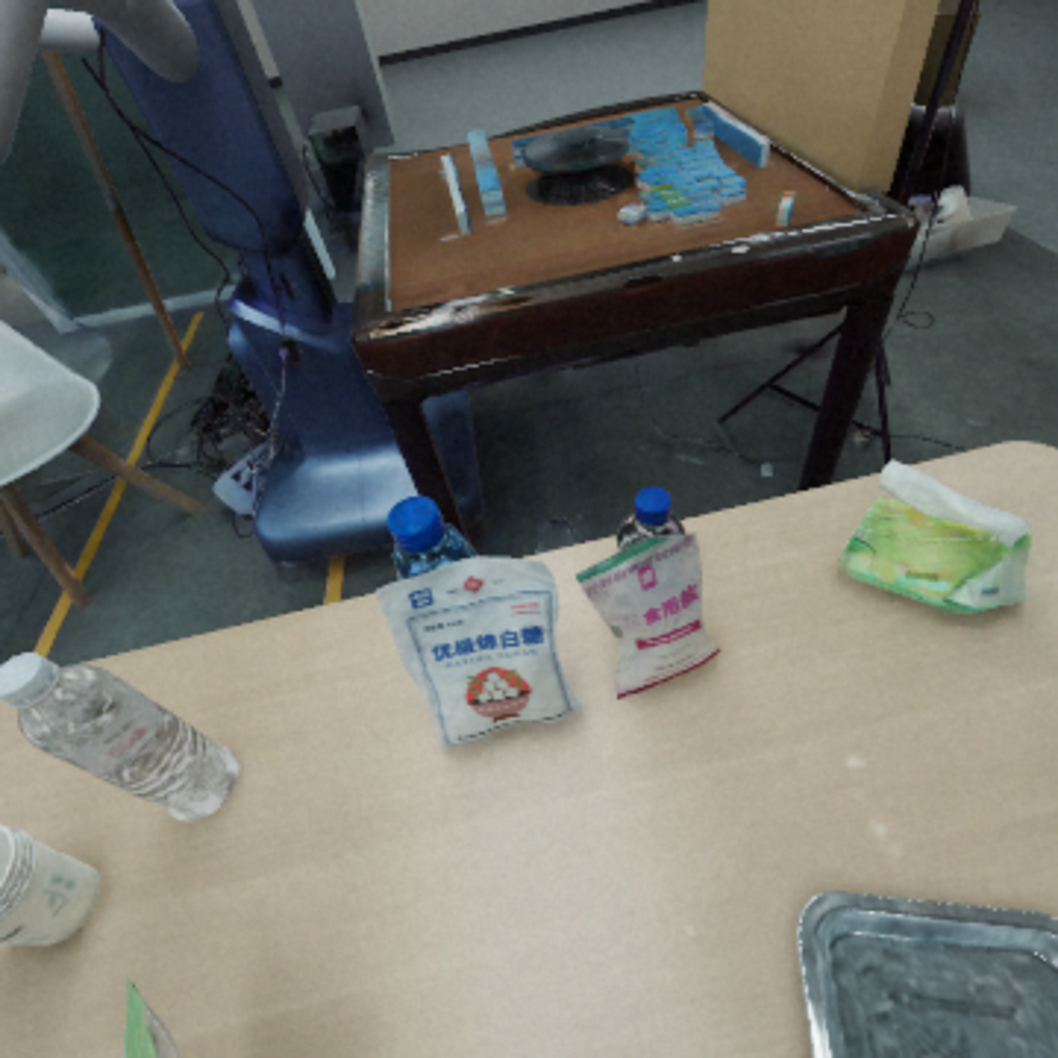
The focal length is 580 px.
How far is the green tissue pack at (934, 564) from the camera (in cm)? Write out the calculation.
True size ~ 7.8 cm
Edges: (925, 601), (946, 520)
Size in the image = sqrt((946 - 925)**2 + (601 - 520)**2) = 84 px
Depth = focal length * true size / size in the image = 580 * 7.8 / 84 = 53.9 cm
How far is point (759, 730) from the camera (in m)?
0.50
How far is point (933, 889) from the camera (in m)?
0.41
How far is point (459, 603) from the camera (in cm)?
44.9
